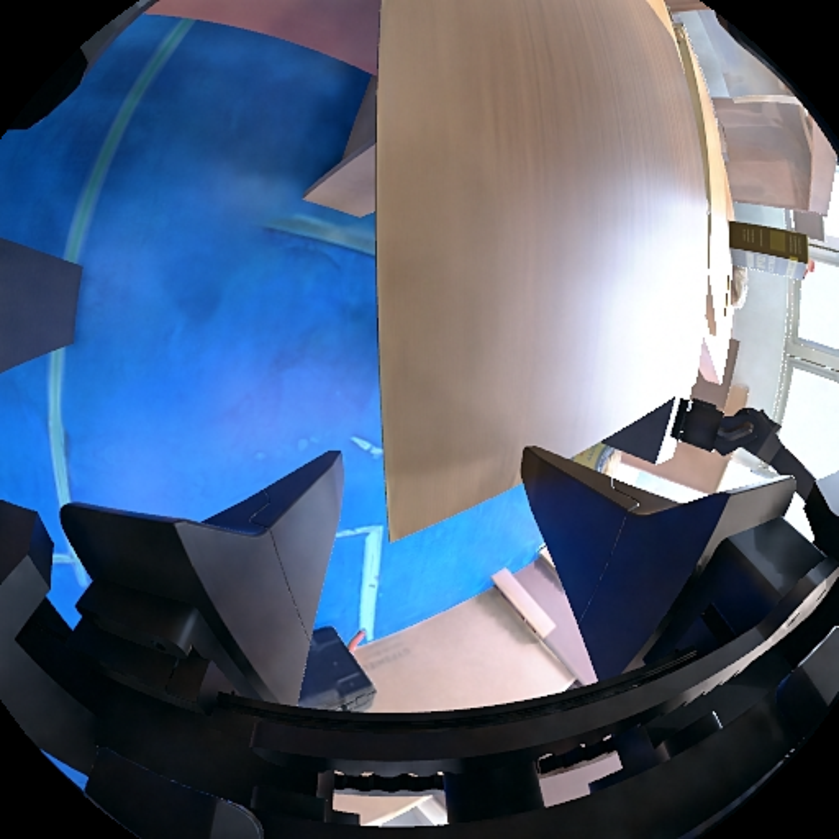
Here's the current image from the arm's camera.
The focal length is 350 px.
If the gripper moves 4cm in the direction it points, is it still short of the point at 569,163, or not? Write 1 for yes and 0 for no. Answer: 0
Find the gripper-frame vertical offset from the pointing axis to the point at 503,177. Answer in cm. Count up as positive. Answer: 8.9
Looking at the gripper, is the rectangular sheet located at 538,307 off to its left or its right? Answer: right
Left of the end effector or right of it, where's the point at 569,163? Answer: right
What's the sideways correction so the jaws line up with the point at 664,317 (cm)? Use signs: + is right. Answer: 16.0
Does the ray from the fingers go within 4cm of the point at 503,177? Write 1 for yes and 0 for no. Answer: 0
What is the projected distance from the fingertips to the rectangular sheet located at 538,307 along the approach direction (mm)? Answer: 14
